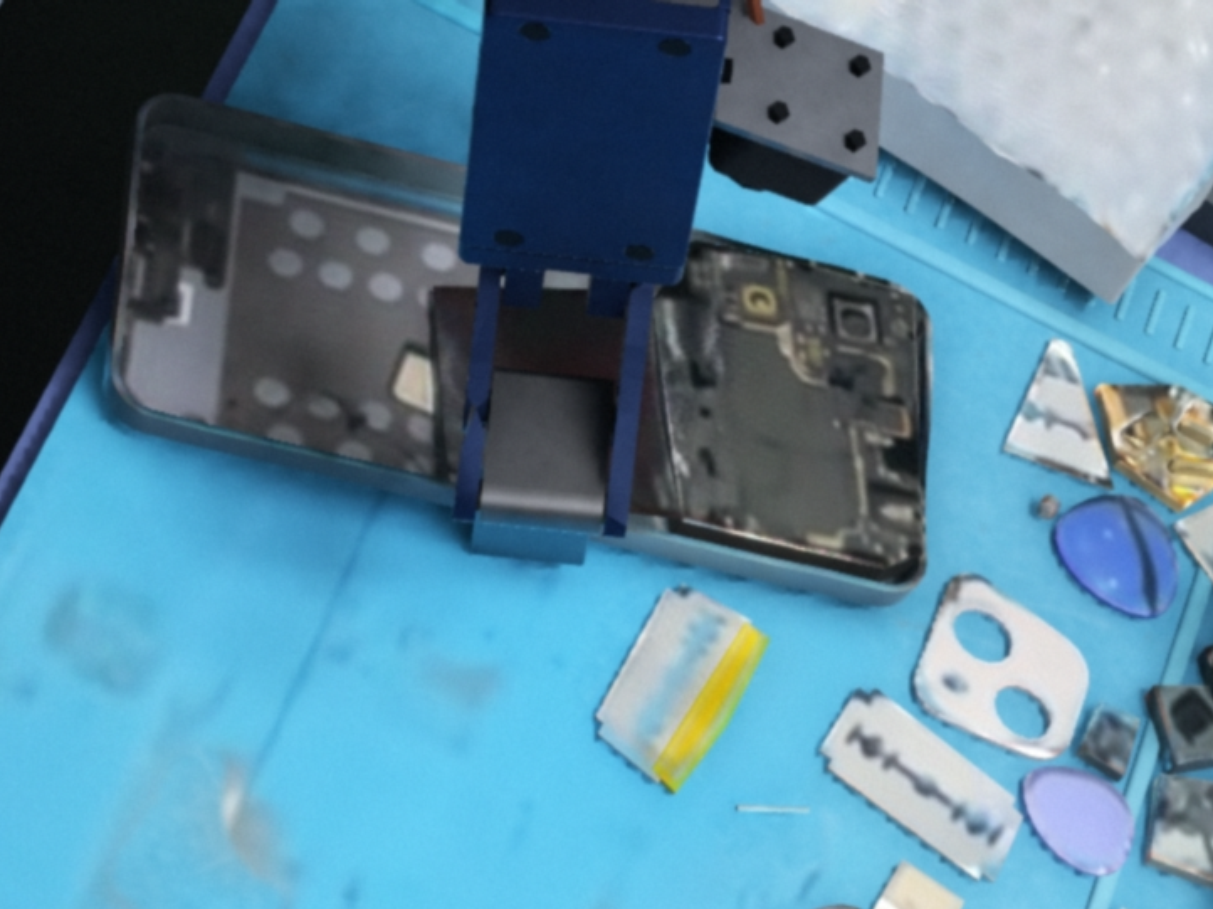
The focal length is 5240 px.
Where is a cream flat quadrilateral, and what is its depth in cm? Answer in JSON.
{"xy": [931, 908], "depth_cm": 100.1}
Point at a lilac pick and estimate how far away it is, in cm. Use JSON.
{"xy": [1101, 844], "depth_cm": 102.5}
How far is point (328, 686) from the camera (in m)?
0.98
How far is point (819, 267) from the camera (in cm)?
106.7
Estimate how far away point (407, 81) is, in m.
1.07
